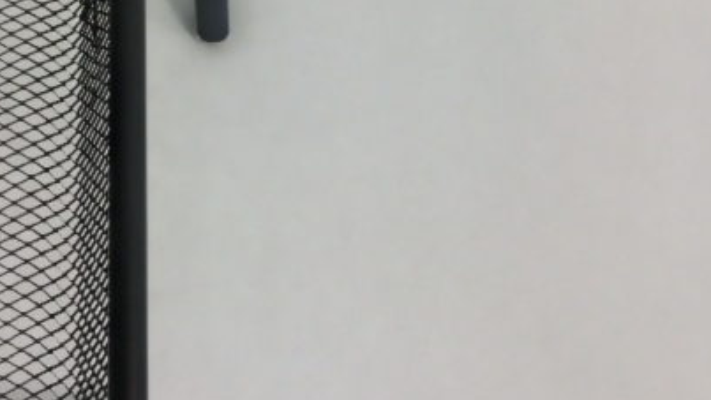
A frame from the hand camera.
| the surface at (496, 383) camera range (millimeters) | 333 |
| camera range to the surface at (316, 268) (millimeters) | 341 |
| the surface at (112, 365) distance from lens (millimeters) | 189 |
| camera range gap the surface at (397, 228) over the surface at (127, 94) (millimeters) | 144 |
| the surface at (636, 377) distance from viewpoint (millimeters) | 337 |
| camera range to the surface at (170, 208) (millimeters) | 343 |
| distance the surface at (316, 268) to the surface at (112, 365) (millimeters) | 155 |
